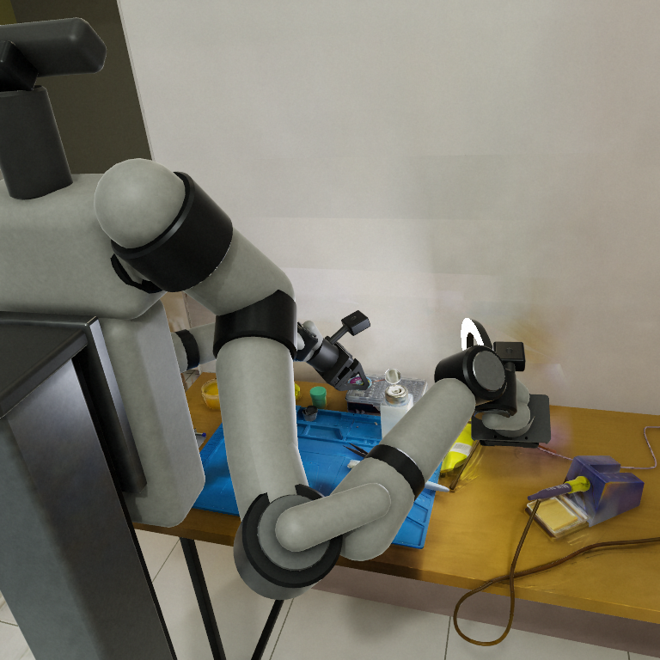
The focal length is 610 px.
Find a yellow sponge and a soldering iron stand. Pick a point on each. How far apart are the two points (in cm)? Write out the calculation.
Yellow sponge: pixel (559, 516), depth ≈ 95.2 cm
Soldering iron stand: pixel (602, 471), depth ≈ 98.1 cm
Offset across the image ≈ 10.4 cm
Depth offset = 98.1 - 95.2 = 2.9 cm
Distance = sqrt(offset across the image^2 + depth offset^2) = sqrt(10.4^2 + 2.9^2) = 10.8 cm
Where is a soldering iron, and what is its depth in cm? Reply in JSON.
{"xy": [574, 485], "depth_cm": 92.9}
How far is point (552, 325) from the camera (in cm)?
115.6
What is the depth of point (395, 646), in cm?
157.8
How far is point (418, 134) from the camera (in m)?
1.06
